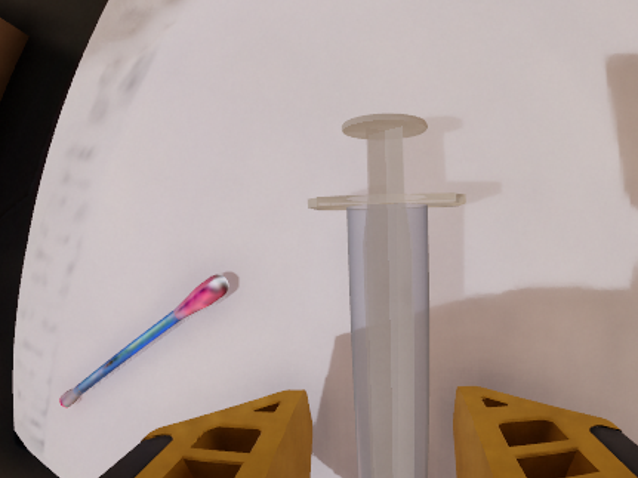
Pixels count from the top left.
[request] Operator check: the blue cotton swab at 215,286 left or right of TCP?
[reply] left
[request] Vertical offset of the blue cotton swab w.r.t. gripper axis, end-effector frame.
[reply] up by 0.8 inches
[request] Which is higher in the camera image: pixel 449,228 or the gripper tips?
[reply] pixel 449,228
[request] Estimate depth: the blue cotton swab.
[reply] 3.8 inches
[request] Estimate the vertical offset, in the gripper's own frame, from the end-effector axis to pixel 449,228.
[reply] up by 1.3 inches
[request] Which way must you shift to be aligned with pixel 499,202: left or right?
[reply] right
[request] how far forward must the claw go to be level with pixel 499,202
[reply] 1.1 inches
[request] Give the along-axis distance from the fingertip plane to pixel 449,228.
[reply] 1.0 inches
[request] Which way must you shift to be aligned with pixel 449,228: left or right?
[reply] right
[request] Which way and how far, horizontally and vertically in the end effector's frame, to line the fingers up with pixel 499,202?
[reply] right by 1.1 inches, then up by 1.6 inches
